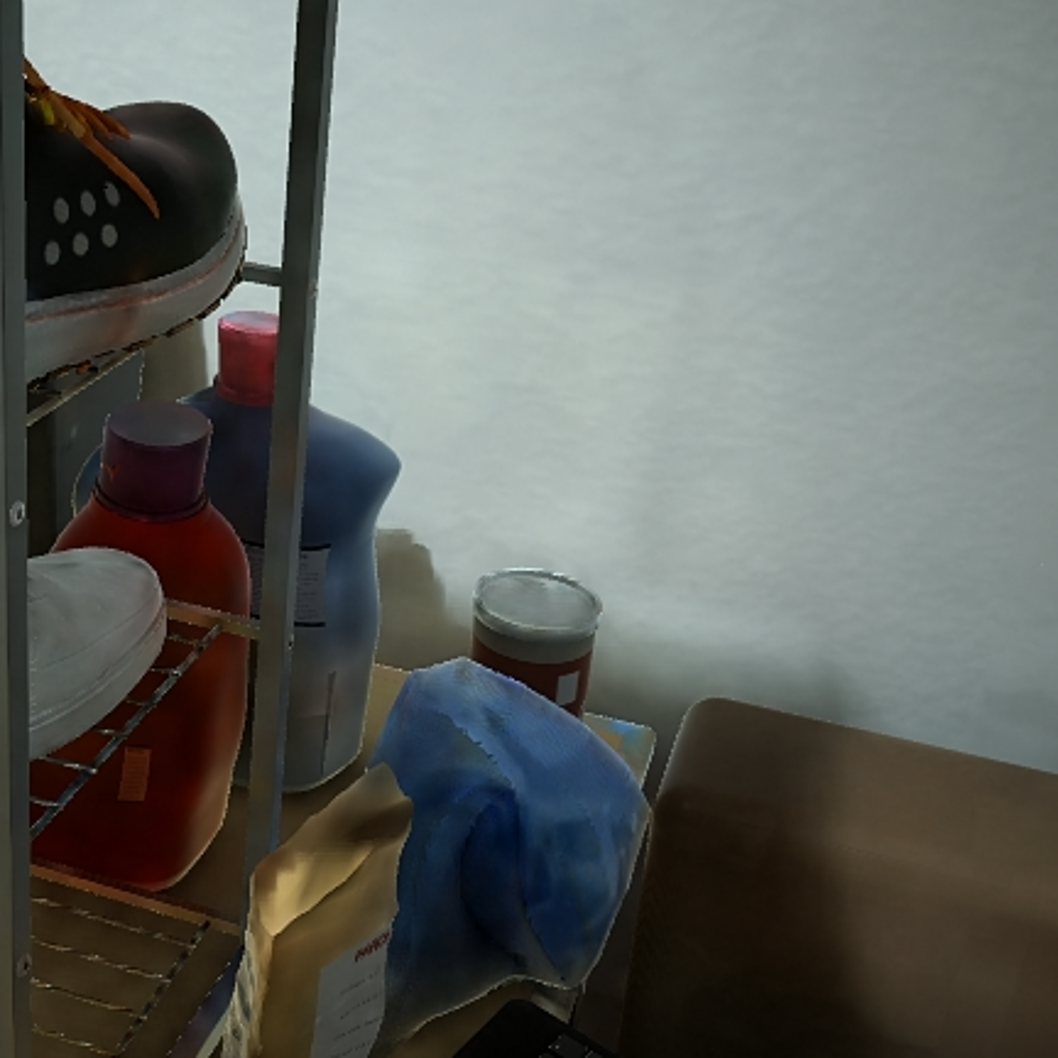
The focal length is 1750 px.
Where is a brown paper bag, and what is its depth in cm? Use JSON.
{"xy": [322, 926], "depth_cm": 78.4}
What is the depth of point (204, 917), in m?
1.016
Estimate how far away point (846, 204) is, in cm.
110.3
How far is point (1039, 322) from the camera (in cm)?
109.2
